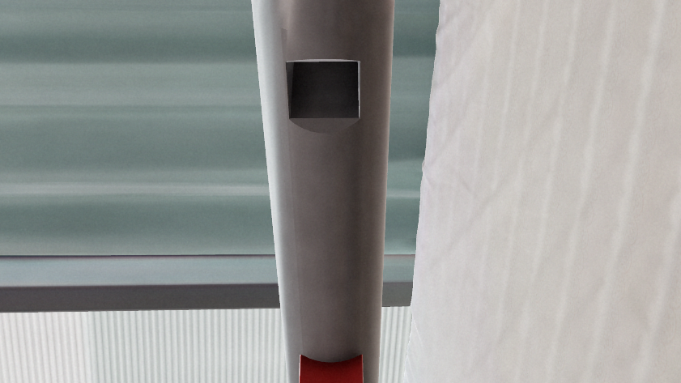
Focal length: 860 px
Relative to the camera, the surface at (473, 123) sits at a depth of 111.5cm.
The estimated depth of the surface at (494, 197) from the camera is 103.4cm.
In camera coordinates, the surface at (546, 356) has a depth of 87.3cm.
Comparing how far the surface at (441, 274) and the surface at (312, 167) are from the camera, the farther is the surface at (441, 274).
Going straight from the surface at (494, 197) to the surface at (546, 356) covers 23.0cm.
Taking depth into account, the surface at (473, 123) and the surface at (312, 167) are 104.9cm apart.
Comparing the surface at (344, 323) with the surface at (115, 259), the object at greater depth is the surface at (115, 259).
